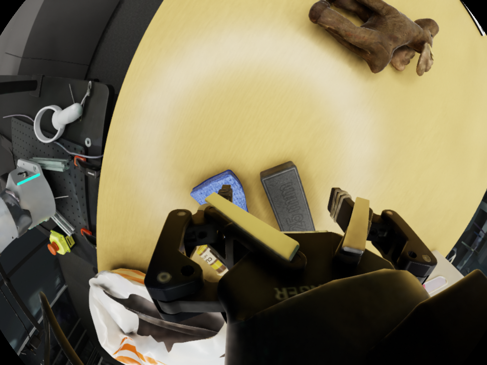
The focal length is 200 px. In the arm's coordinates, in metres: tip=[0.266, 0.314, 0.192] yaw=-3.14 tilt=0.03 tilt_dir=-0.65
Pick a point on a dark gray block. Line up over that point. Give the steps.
Dark gray block: at (287, 183)
Going straight down, the gripper lands at: (268, 160)
Gap right in the image ~ 0.022 m
Gap up in the image ~ -0.022 m
Image right, in the arm's axes = (cos(yaw), sin(yaw)) = (cos(-3.14), sin(-3.14)) = (-1.000, -0.002)
Image up, in the arm's axes = (-sin(yaw), cos(yaw)) = (0.002, -1.000)
Move = gap right * image right + gap up * image up = 0.022 * (-1.000, -0.002) + (-0.022) * (0.002, -1.000) = (-0.022, 0.022) m
Target = tip + move = (0.266, 0.314) + (-0.022, 0.022) = (0.244, 0.336) m
Length of the move = sqrt((-0.022)**2 + 0.022**2) = 0.031 m
Lined up before moving (within 0.02 m)? 0.031 >= 0.02, so no
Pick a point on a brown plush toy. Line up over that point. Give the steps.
Brown plush toy: at (386, 30)
Going straight down, the gripper lands at: (268, 160)
Gap right in the image ~ 0.138 m
Gap up in the image ~ 0.195 m
Image right, in the arm's axes = (cos(yaw), sin(yaw)) = (cos(-3.14), sin(-3.14)) = (-1.000, -0.002)
Image up, in the arm's axes = (-sin(yaw), cos(yaw)) = (0.002, -1.000)
Move = gap right * image right + gap up * image up = 0.138 * (-1.000, -0.002) + 0.195 * (0.002, -1.000) = (-0.138, -0.195) m
Target = tip + move = (0.266, 0.314) + (-0.138, -0.195) = (0.128, 0.119) m
Length of the move = sqrt((-0.138)**2 + (-0.195)**2) = 0.239 m
Lined up before moving (within 0.02 m)? 0.239 >= 0.02, so no
